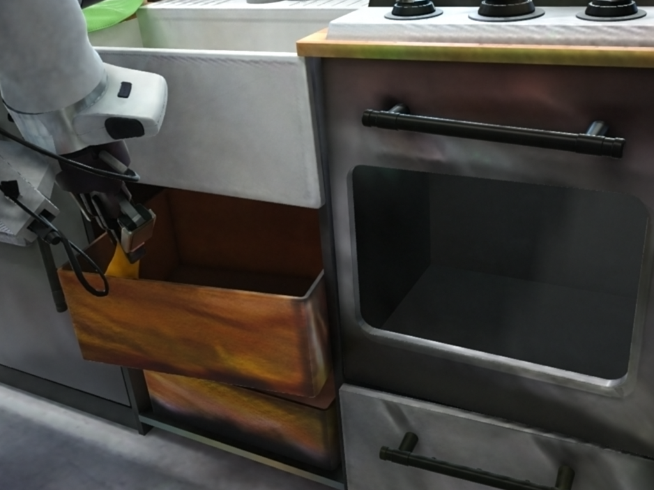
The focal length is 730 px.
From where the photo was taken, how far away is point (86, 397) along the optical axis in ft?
3.559

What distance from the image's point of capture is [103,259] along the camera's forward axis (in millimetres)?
879

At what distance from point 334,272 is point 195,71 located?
24.1 centimetres

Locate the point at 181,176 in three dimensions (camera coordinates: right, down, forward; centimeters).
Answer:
(-15.4, -7.3, 76.7)

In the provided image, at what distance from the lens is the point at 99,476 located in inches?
38.62

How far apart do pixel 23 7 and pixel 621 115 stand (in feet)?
1.468

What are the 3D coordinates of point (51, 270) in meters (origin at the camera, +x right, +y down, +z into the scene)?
(-0.349, 0.033, 0.918)

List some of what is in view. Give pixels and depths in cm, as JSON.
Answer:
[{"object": "stove knob", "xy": [508, 6], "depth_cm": 56.7}]

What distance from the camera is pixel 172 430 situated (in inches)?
39.55

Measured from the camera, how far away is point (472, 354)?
0.713m

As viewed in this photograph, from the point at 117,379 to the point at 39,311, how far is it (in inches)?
5.93

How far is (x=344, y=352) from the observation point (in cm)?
78.7

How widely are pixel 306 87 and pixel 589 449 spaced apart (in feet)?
1.400

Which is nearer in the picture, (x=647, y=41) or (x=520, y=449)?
(x=647, y=41)

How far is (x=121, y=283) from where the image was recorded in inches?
30.67

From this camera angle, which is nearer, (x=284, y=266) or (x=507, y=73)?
(x=507, y=73)

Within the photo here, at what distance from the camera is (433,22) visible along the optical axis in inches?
23.06

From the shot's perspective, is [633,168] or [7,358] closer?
[633,168]
